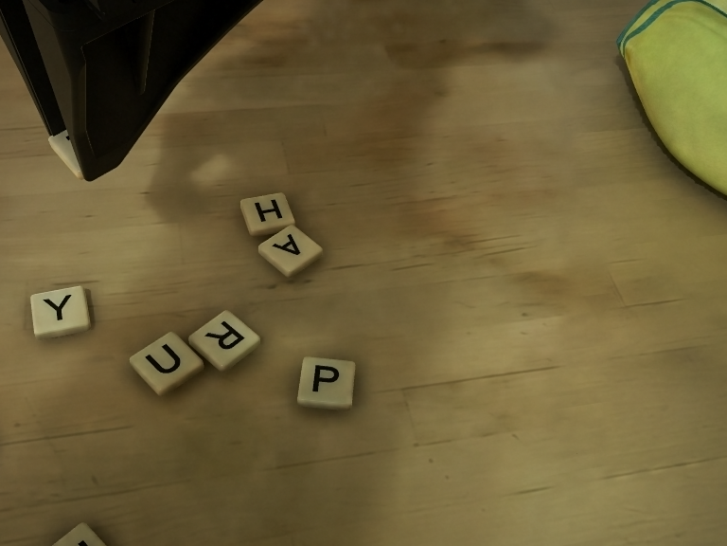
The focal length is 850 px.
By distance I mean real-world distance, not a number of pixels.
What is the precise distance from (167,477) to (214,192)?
133mm

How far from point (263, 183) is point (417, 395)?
0.123 meters

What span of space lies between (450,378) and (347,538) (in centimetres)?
7.2

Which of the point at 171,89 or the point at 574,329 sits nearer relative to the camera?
the point at 171,89

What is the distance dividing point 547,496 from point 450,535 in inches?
1.46

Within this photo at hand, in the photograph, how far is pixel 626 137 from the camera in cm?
41.3

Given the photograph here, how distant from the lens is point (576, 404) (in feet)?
1.015

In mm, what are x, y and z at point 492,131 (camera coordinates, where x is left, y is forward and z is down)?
(-62, 408, -68)

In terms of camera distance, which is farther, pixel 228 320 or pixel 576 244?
pixel 576 244

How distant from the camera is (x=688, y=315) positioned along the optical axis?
1.122ft

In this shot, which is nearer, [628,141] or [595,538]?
[595,538]

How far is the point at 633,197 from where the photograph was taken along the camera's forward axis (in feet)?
1.264

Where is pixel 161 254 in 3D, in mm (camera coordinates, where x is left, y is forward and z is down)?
(80, 339, -7)

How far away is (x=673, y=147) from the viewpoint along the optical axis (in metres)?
0.390

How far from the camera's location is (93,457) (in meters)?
0.280

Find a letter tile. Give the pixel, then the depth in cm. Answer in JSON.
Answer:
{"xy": [291, 260], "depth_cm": 33.7}

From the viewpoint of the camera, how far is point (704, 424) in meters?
0.308

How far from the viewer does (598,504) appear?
28.4 cm
